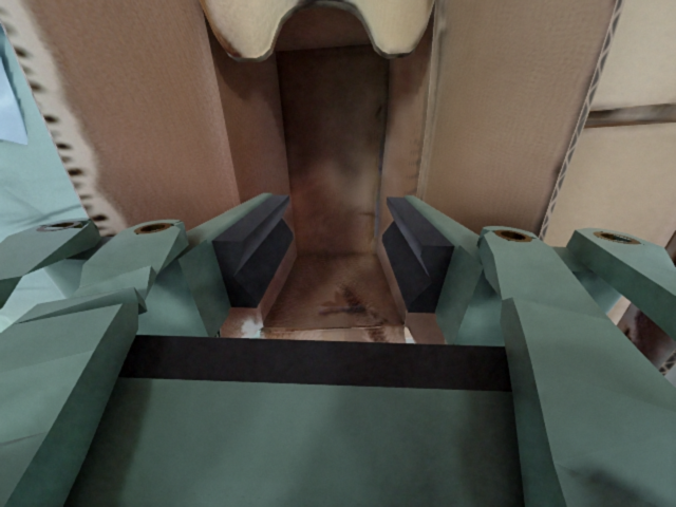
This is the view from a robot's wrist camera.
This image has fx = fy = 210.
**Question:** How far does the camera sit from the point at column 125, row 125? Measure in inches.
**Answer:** Roughly 3.0 in from the viewpoint.

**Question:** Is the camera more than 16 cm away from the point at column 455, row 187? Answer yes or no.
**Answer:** no

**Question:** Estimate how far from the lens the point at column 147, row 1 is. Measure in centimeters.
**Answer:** About 7.7 cm from the camera.

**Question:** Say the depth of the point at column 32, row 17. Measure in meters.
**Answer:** Roughly 0.059 m from the viewpoint.

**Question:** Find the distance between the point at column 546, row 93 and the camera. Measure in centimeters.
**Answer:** The point at column 546, row 93 sits about 6.5 cm away.

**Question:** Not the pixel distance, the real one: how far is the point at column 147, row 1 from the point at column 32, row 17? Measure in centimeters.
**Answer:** The distance is about 3.6 cm.

